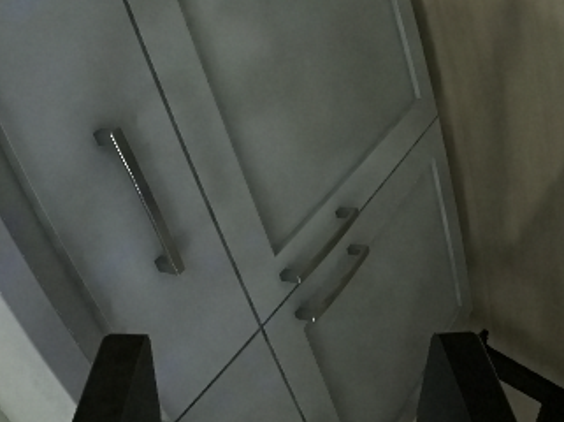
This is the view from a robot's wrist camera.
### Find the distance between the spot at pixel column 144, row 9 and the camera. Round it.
20 inches

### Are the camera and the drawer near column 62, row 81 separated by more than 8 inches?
Yes

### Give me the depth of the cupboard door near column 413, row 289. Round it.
40 inches

